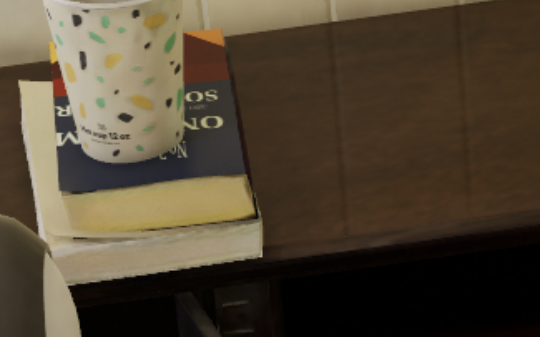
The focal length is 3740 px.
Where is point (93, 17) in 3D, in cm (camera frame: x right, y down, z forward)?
(-9.9, -8.5, 210.6)

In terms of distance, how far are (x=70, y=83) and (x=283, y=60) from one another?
254 mm

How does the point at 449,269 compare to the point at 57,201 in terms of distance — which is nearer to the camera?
the point at 57,201

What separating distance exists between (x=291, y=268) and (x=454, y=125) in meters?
0.162

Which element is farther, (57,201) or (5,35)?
(5,35)

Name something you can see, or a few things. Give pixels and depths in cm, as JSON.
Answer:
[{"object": "paper cup", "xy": [135, 110], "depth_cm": 214.3}]

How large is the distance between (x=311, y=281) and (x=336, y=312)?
4.2 centimetres

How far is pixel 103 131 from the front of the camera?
2.154 meters

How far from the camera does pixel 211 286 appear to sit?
2.192m

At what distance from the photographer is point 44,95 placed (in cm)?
230.1

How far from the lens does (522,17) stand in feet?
7.854

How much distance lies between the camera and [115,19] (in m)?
2.105

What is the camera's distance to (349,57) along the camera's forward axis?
2.367 metres

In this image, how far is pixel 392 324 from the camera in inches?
91.13

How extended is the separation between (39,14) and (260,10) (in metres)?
0.144

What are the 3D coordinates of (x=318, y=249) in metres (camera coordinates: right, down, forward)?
(0.028, 0.047, 2.178)

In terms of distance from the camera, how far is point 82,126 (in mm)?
2165
